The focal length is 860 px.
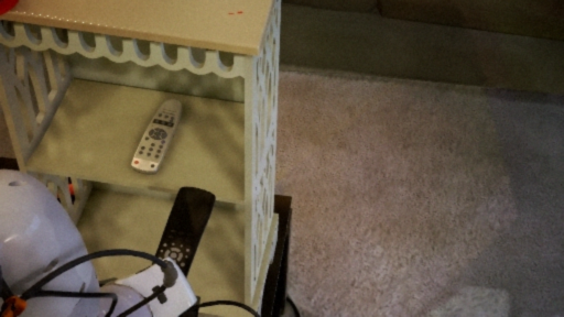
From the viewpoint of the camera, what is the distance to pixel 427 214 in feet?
7.87

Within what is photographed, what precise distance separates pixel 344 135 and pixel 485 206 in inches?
18.36

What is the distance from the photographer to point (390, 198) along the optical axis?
2.43m

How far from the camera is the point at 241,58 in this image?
1.18m

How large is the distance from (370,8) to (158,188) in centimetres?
133.0

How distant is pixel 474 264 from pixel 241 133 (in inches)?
40.73

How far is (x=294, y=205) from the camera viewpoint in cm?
240.6

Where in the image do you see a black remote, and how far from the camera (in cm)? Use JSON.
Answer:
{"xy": [185, 231], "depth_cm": 123.1}

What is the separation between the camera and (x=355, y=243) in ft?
7.62

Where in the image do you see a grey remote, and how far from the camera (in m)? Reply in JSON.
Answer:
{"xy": [147, 155], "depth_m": 1.428}

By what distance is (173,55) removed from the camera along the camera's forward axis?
149.7cm

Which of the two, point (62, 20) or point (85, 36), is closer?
point (62, 20)

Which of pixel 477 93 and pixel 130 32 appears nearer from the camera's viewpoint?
pixel 130 32

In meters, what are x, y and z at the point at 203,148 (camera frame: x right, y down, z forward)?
(-0.134, -0.018, 1.466)

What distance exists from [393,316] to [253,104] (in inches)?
42.85

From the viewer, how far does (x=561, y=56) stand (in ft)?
8.46

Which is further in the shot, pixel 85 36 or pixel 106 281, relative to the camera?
pixel 85 36

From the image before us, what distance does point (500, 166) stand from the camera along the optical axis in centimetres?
252.9

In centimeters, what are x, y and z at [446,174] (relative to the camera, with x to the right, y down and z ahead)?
(47.7, 4.6, 250.3)
